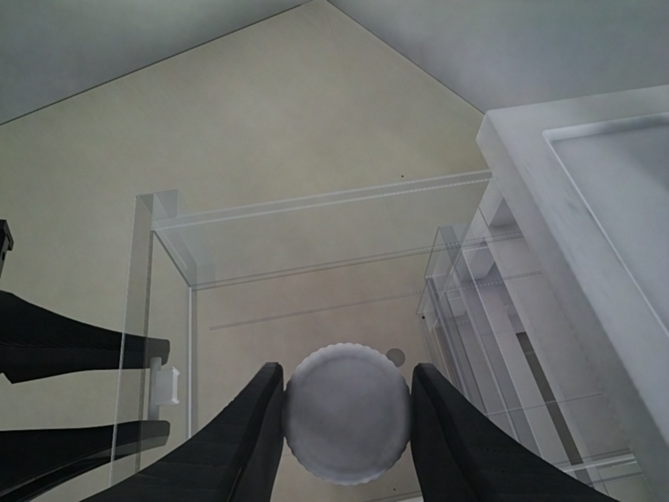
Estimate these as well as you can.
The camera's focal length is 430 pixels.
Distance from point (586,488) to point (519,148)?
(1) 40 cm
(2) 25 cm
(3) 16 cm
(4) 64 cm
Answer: 3
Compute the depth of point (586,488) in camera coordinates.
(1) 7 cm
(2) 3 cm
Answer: 1
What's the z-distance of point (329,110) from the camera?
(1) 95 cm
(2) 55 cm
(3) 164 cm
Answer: 2
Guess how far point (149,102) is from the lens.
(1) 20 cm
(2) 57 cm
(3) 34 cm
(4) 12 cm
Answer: 2
